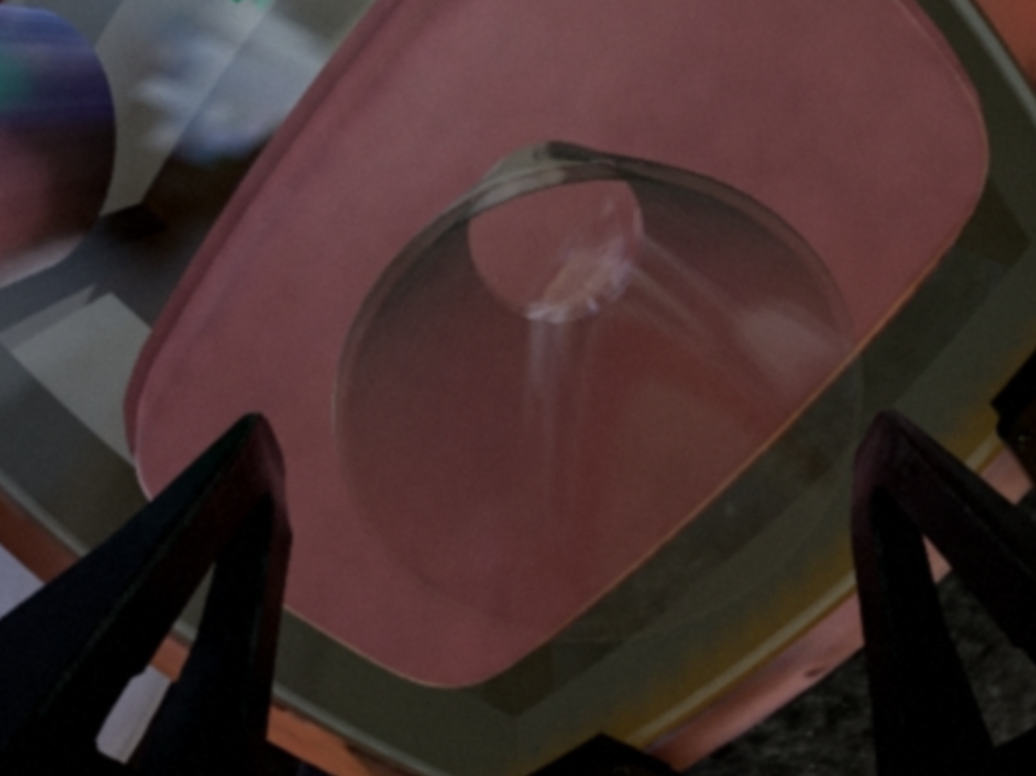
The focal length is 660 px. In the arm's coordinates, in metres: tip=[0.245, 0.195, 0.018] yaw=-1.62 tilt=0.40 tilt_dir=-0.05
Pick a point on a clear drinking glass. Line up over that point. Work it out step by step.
Clear drinking glass: pixel (597, 447)
Spot straight below the gripper: (550, 280)
Gap right in the picture ≈ 0.006 m
Gap up in the picture ≈ -0.014 m
Picture right, in the arm's axes = (cos(yaw), sin(yaw)) = (cos(-1.62), sin(-1.62)) = (-0.049, -0.999)
Picture up, in the arm's axes = (-sin(yaw), cos(yaw)) = (0.999, -0.049)
Move = gap right × picture right + gap up × picture up = 0.006 × (-0.049, -0.999) + (-0.014) × (0.999, -0.049) = (-0.014, -0.005) m
Target = tip + move = (0.245, 0.195) + (-0.014, -0.005) = (0.231, 0.190) m
Length of the move = √((-0.014)² + (-0.005)²) = 0.015 m
Lined up already (within 0.02 m)? 0.015 < 0.02, so yes
